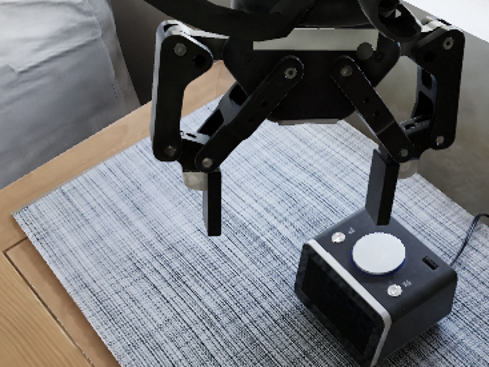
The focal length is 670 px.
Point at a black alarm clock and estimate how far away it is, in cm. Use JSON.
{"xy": [349, 294], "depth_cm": 49.9}
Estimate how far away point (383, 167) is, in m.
0.348
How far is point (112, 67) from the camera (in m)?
0.985
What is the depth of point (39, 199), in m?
0.686
